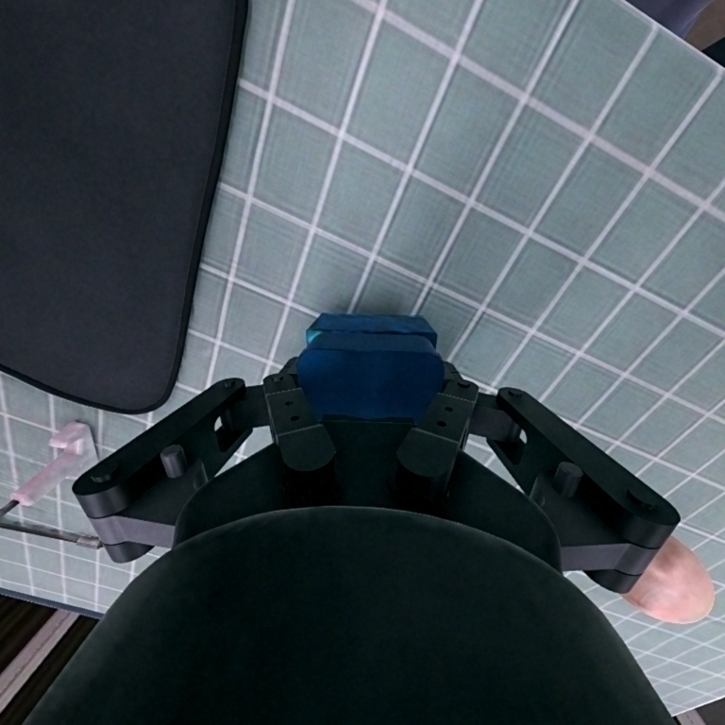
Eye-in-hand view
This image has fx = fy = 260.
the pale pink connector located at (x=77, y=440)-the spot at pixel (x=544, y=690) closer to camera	spot at pixel (x=544, y=690)
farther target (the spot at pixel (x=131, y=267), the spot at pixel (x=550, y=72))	spot at pixel (x=131, y=267)
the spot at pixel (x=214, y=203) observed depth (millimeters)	151
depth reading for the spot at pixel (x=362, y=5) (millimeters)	117
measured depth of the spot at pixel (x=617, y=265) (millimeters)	155
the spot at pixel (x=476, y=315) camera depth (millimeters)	170
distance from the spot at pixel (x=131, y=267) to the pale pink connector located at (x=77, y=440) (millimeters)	161
